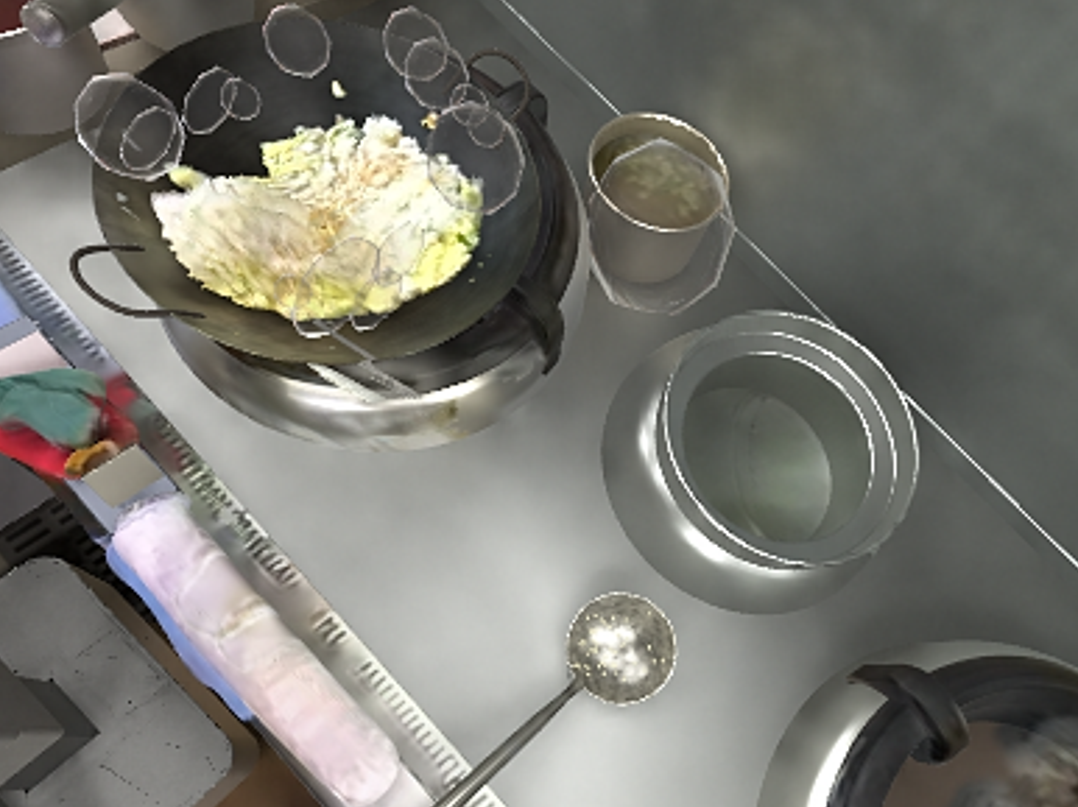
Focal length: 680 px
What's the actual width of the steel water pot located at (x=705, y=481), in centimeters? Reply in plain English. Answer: Approximately 38.7 centimeters.
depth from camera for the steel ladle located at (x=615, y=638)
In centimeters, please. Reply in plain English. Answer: The depth is 81.9 centimeters.
